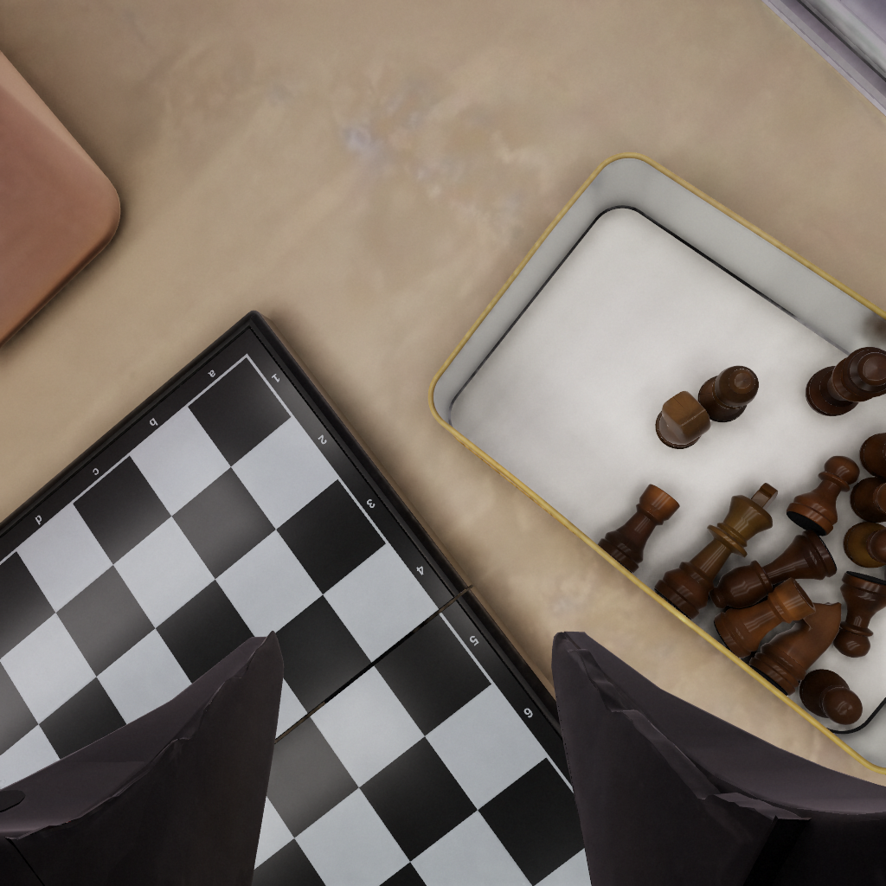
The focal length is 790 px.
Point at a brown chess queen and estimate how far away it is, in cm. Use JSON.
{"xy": [829, 385], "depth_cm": 27.3}
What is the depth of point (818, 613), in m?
0.27
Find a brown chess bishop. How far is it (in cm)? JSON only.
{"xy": [802, 561], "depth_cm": 27.1}
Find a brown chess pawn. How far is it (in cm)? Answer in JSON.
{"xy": [839, 698], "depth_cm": 25.3}
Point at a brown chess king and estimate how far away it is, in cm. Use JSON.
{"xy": [737, 527], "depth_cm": 27.7}
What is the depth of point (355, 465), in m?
0.31
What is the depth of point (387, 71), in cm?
33.8
